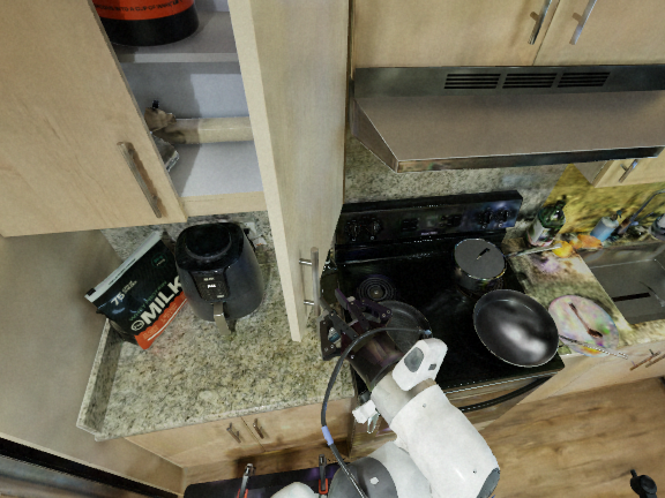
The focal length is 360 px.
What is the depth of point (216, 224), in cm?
125.2
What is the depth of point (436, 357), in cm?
49.7
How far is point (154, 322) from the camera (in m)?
1.25
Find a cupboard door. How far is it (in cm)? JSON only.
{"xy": [278, 90], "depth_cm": 36.4}
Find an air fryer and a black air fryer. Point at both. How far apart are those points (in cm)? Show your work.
Air fryer: at (221, 309), depth ≈ 123.4 cm
Black air fryer: at (210, 248), depth ≈ 118.6 cm
Difference in the image plane ≈ 21.0 cm
Depth difference = 123.4 − 118.6 = 4.8 cm
Total distance = √(difference in the image plane² + depth difference²) = √(21.0² + 4.8²) = 21.5 cm
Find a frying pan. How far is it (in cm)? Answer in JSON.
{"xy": [527, 325], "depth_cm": 138.8}
